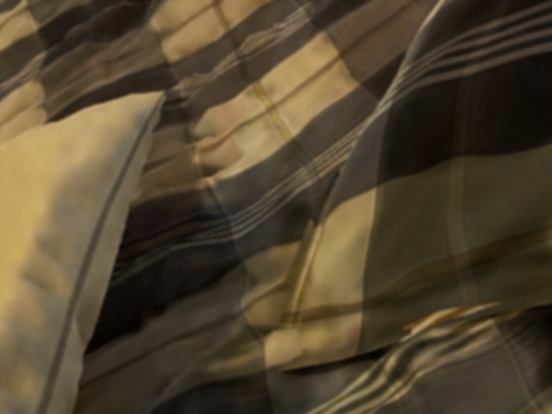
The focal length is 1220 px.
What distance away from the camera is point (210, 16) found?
1408mm

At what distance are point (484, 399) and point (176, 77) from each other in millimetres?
712

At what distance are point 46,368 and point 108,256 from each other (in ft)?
0.443

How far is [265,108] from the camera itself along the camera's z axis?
117.5 cm

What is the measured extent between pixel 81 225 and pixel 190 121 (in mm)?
432

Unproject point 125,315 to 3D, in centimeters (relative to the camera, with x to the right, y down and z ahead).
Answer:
(-12.0, 8.6, 97.0)

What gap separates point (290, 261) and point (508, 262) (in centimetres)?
23.1

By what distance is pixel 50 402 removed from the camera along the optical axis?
2.298ft

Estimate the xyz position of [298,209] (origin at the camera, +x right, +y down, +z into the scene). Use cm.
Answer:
(1.9, 0.2, 100.0)

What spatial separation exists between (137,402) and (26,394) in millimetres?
162

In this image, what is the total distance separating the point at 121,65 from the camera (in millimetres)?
1410

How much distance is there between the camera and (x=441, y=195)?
0.774 metres

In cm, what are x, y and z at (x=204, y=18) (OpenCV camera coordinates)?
(-8.2, -21.8, 141.5)

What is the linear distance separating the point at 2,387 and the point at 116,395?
0.174 metres

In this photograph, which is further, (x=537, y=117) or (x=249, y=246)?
(x=249, y=246)

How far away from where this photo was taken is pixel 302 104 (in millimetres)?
1141

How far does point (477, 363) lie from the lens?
2.397 feet

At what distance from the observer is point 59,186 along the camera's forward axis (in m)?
0.838

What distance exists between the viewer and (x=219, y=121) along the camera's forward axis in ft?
3.952
